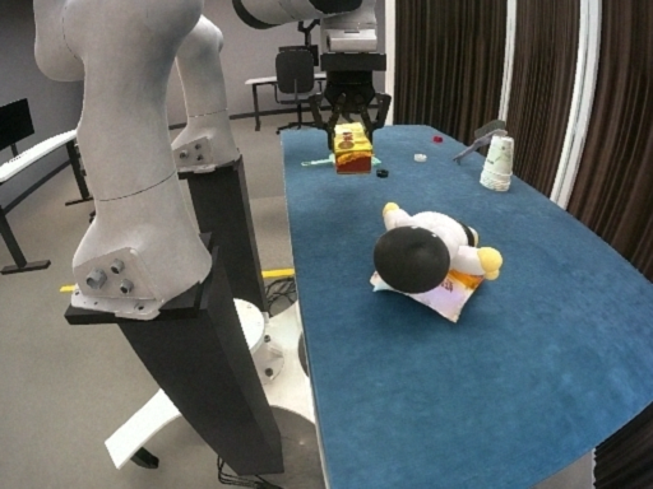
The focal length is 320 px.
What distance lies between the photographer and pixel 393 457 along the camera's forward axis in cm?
21.0

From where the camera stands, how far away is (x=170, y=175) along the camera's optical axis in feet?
1.065

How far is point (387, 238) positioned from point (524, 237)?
1.034 ft

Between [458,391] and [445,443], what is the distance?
2.20 inches

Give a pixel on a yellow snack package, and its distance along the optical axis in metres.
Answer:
[353, 140], 0.478 metres

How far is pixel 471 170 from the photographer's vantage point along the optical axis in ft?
2.413

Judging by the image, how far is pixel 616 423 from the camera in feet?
0.603

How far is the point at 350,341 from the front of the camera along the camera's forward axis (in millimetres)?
317

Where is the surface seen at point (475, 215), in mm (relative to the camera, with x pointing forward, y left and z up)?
(533, -271, 52)

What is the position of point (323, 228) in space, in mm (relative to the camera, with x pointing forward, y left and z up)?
(509, 5, 26)

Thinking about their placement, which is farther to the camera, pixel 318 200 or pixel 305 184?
pixel 305 184

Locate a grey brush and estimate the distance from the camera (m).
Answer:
(485,133), 0.640 m

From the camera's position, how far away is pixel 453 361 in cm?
28.6

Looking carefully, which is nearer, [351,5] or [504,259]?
[351,5]

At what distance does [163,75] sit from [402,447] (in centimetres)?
40.5

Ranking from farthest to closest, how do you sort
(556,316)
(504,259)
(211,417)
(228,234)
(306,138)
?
(306,138) > (228,234) > (211,417) > (504,259) > (556,316)

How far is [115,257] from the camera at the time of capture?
31.0 centimetres

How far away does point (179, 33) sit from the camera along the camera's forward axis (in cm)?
21.6

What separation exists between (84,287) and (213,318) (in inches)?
7.45
